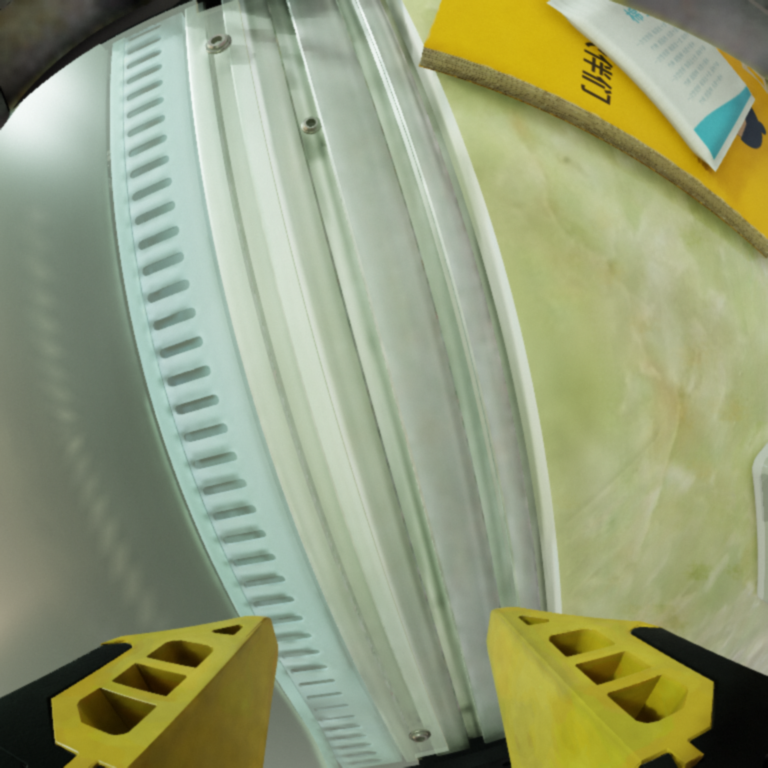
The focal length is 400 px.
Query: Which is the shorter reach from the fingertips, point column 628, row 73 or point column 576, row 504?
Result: point column 576, row 504
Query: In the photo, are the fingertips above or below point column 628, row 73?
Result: below
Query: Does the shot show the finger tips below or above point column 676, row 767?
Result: above
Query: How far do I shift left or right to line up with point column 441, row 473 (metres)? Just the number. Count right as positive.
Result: +0.023
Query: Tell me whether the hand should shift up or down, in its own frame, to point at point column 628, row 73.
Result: up
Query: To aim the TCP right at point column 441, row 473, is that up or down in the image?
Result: up
